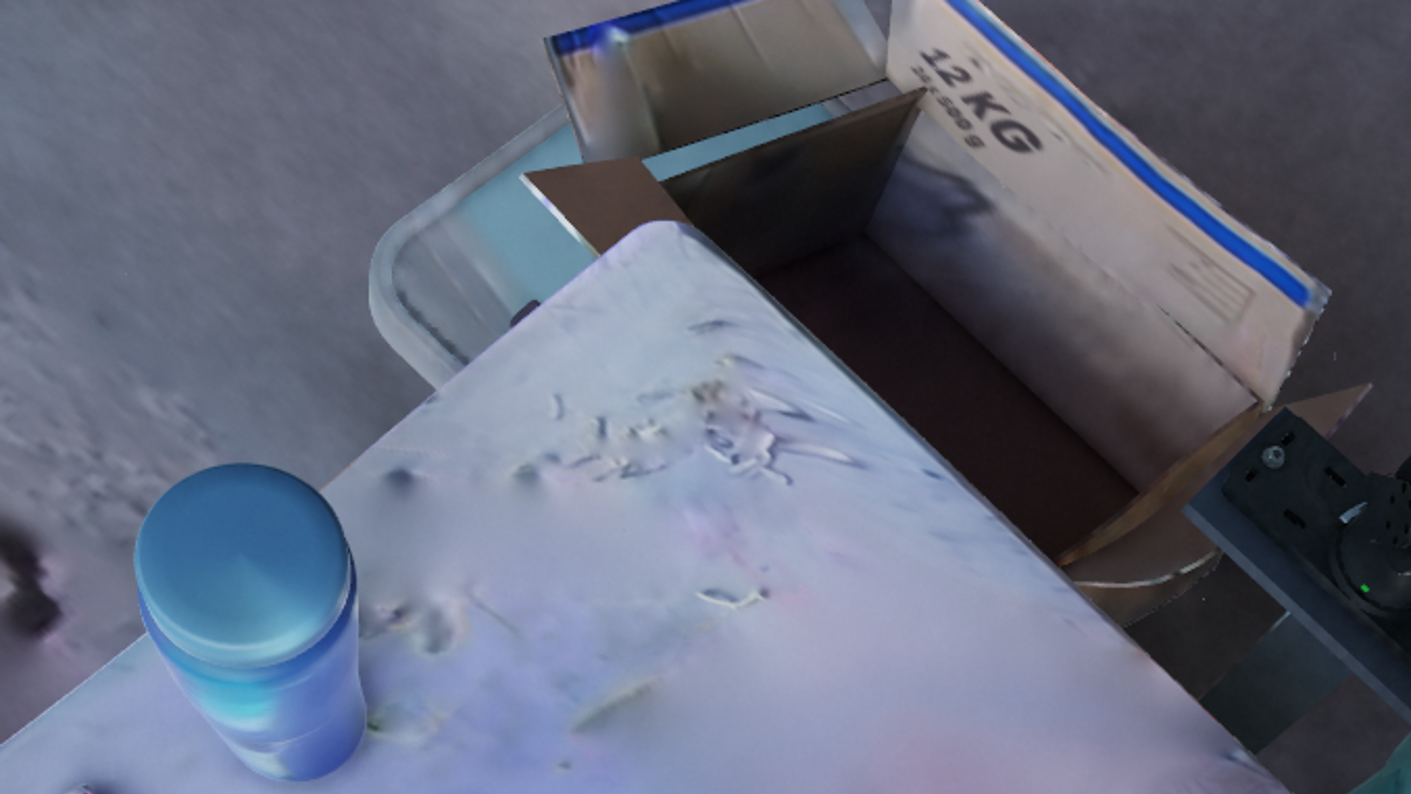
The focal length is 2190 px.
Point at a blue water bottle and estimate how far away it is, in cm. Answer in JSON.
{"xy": [311, 709], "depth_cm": 100.4}
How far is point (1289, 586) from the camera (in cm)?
124.8
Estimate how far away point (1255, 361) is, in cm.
155.7
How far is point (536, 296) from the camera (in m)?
1.754
